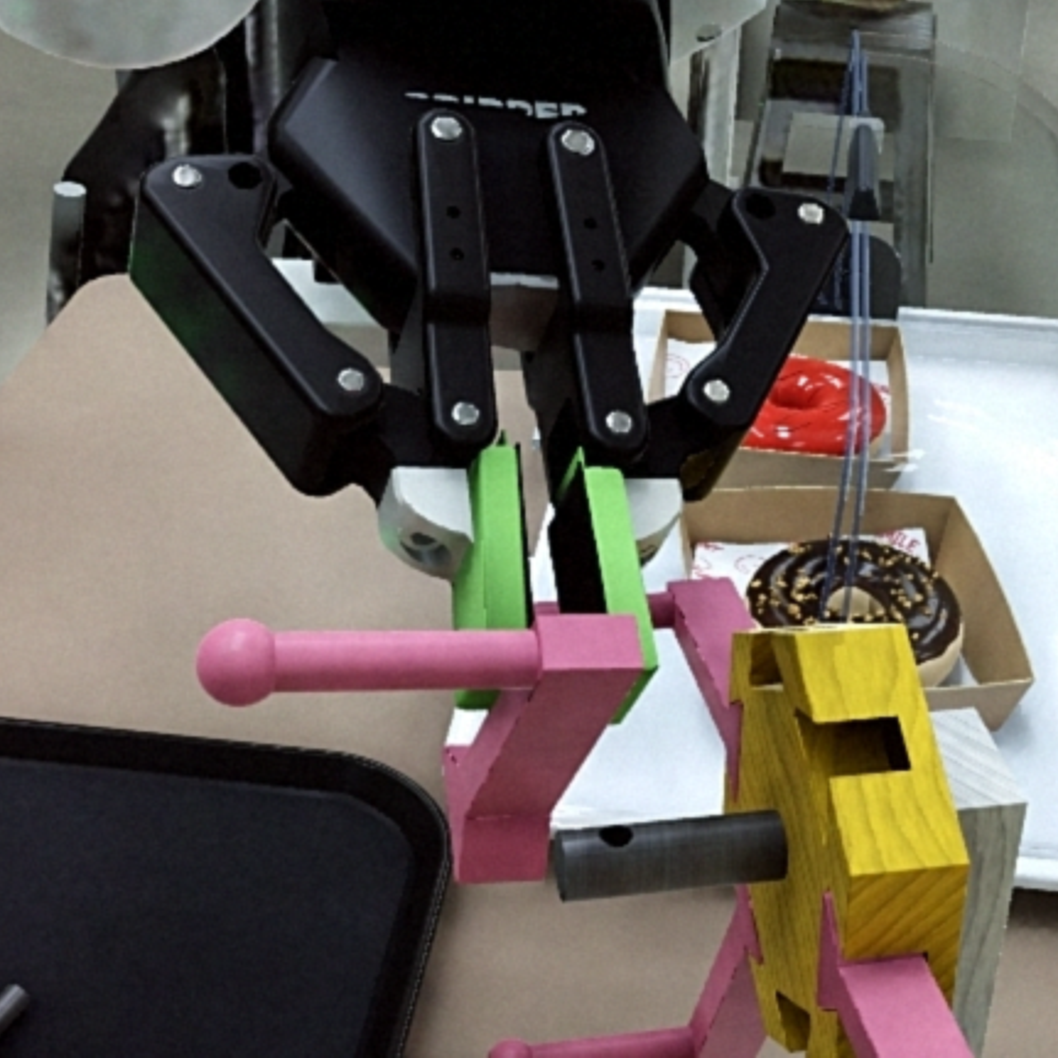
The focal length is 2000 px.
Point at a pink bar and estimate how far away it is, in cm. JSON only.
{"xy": [907, 1027], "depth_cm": 34.4}
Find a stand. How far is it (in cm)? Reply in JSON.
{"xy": [880, 830], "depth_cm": 35.5}
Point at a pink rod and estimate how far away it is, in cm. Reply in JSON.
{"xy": [548, 720], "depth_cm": 31.8}
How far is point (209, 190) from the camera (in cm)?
34.1
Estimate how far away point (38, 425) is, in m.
1.018
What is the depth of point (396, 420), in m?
0.334
